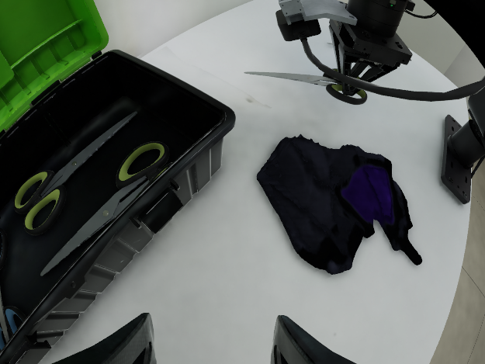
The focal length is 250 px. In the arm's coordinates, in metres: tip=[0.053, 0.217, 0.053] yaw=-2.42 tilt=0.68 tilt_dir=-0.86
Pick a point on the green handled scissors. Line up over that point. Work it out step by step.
Green handled scissors: pixel (53, 188)
Where the gripper would land: (213, 314)
Gap right in the image ~ -0.191 m
Gap up in the image ~ 0.125 m
Image right, in the arm's axes = (cos(yaw), sin(yaw)) = (cos(-2.42), sin(-2.42)) = (-0.751, -0.661)
Image up, in the arm's axes = (-sin(yaw), cos(yaw)) = (0.661, -0.751)
Move = gap right * image right + gap up * image up = -0.191 * (-0.751, -0.661) + 0.125 * (0.661, -0.751) = (0.226, 0.032) m
Target = tip + move = (0.053, 0.217) + (0.226, 0.032) = (0.279, 0.249) m
Distance to move = sqrt(0.226**2 + 0.032**2) = 0.228 m
Lined up to begin with (within 0.02 m)? 0.228 >= 0.02, so no
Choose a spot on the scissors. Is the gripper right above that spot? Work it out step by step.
Scissors: pixel (92, 224)
Where the gripper would land: (213, 314)
Gap right in the image ~ -0.126 m
Gap up in the image ~ 0.082 m
Image right, in the arm's axes = (cos(yaw), sin(yaw)) = (cos(-2.42), sin(-2.42)) = (-0.751, -0.661)
Image up, in the arm's axes = (-sin(yaw), cos(yaw)) = (0.661, -0.751)
Move = gap right * image right + gap up * image up = -0.126 * (-0.751, -0.661) + 0.082 * (0.661, -0.751) = (0.149, 0.022) m
Target = tip + move = (0.053, 0.217) + (0.149, 0.022) = (0.202, 0.239) m
Distance to move = sqrt(0.149**2 + 0.022**2) = 0.151 m
Lined up (within 0.02 m)? 0.151 >= 0.02, so no
